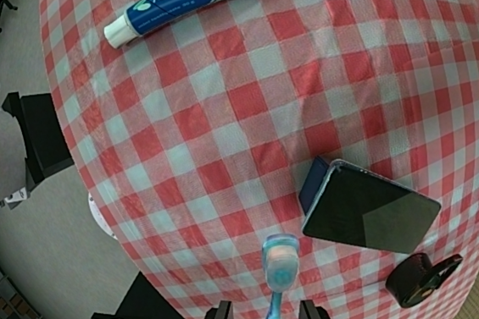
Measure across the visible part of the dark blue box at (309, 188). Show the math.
Physical span ~ 5.3 cm
Endpoints: (301, 206), (324, 157)
Span in the image = sqrt((324 - 301)**2 + (206 - 157)**2) = 54 px
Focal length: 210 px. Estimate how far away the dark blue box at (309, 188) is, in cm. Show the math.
Distance from the camera = focal length * physical span / span in the image = 210 * 5.3 / 54 = 20.6 cm
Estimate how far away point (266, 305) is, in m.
0.291
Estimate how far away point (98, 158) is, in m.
0.213
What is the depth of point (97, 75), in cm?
18.1
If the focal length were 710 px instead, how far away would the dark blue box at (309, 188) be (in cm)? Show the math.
Distance from the camera = focal length * physical span / span in the image = 710 * 5.3 / 54 = 69.7 cm
